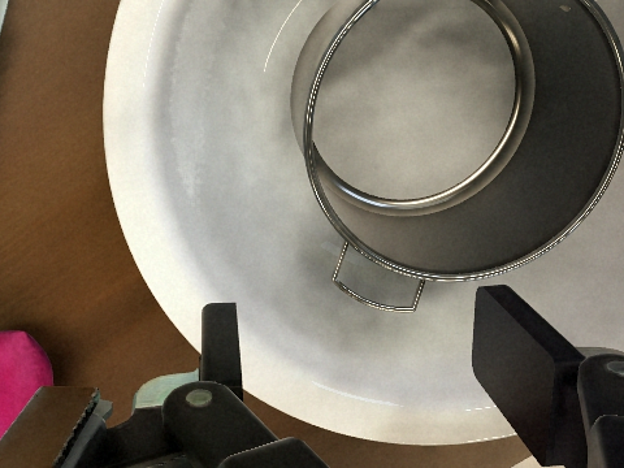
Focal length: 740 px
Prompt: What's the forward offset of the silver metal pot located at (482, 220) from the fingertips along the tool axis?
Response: 9.3 cm

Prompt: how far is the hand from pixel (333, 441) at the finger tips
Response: 17.5 cm

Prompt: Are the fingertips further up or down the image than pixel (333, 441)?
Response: up

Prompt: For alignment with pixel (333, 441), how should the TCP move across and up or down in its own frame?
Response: right by 2.3 cm; down by 11.7 cm

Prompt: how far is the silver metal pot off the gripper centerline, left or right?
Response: right by 6.6 cm

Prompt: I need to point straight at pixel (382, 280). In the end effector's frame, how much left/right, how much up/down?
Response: right by 3.6 cm; down by 3.4 cm

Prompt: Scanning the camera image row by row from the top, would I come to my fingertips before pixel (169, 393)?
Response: yes

